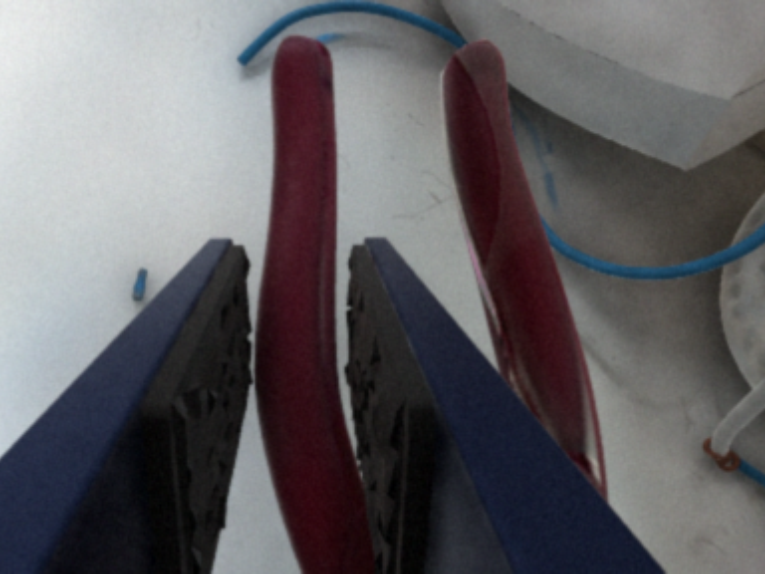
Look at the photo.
Give the up/down error between the gripper's forward axis and the whitish cord at [744, 411], measured in the wrist camera view. [centimetres] A rough figure will do.
6 cm down
Would you say the whitish cord at [744, 411] is left or right of the gripper?
right
What's the approach-axis offset to the whitish cord at [744, 411] from the fingertips? [centimetres] A rough figure will do.
6 cm
